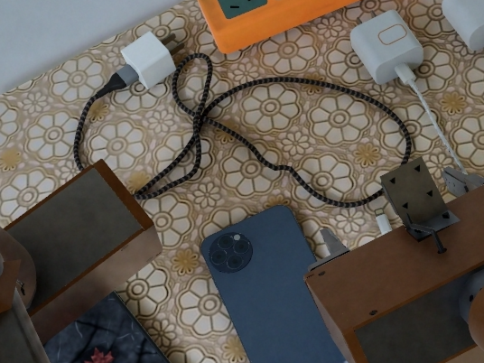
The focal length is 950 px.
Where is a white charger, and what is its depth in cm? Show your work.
Position in the image: (375, 42)
Opposite edges: (364, 66), (412, 33)
Span in pixels = sqrt((412 - 364)**2 + (66 - 33)**2) = 58 px
Real span ~ 4.4 cm
Distance from the camera = focal length * real span / span in pixels = 950 * 4.4 / 58 = 72.1 cm
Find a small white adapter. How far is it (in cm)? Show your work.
Position in the image: (148, 59)
Opposite edges: (98, 94), (166, 47)
Span in pixels = sqrt((166 - 98)**2 + (94 - 47)**2) = 83 px
Real span ~ 6.5 cm
Distance from the camera = focal length * real span / span in pixels = 950 * 6.5 / 83 = 74.4 cm
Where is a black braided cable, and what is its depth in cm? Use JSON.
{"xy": [265, 162], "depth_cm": 70.2}
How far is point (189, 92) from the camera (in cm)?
75.8
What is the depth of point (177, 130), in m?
0.742
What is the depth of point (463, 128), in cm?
71.1
